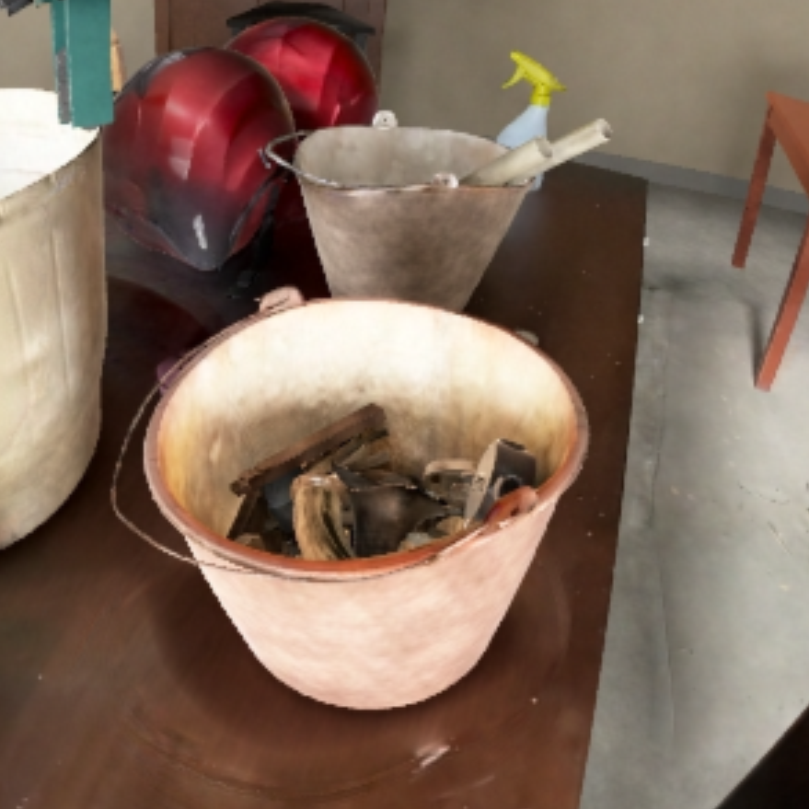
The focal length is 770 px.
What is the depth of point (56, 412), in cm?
50.0
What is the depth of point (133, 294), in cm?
83.2
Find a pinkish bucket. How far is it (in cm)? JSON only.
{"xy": [340, 363], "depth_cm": 53.4}
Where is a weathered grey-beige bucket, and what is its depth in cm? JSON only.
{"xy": [365, 180], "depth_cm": 86.1}
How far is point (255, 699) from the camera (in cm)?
48.3
